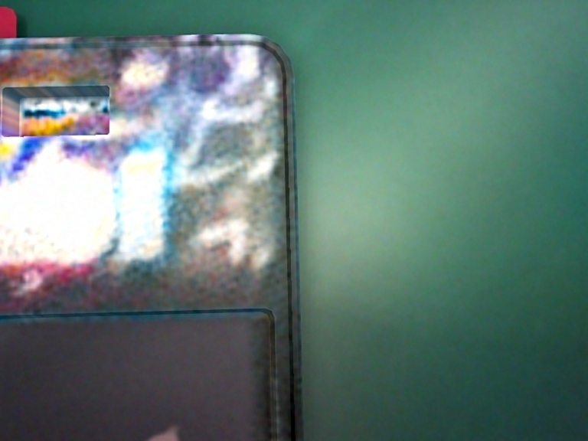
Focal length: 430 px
The distance from the camera to the spot at <50, 363> comes out to 9.0cm.
The spot at <155, 240> lies at roughly 9.0cm from the camera.
By my estimate, the spot at <114, 128> is 9.1cm from the camera.
Relative to the camera, the spot at <254, 195> sits at a depth of 9.1cm.
